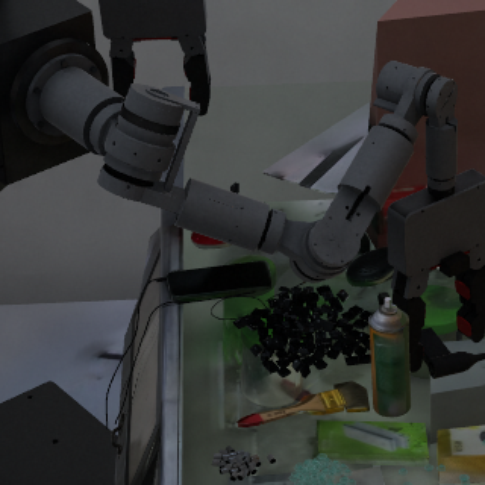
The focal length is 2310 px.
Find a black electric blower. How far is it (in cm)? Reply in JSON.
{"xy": [434, 350], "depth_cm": 364.6}
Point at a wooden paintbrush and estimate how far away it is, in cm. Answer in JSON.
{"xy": [343, 397], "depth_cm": 357.9}
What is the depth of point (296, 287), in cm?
382.6
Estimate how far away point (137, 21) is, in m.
3.921
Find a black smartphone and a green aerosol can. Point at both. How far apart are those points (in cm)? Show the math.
Black smartphone: at (246, 275), depth ≈ 386.1 cm
Green aerosol can: at (397, 340), depth ≈ 346.8 cm
Difference across the image ≈ 26.0 cm
Depth difference = 386.1 - 346.8 = 39.3 cm
Total distance = sqrt(difference across the image^2 + depth difference^2) = sqrt(26.0^2 + 39.3^2) = 47.1 cm
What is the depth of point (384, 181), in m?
3.355
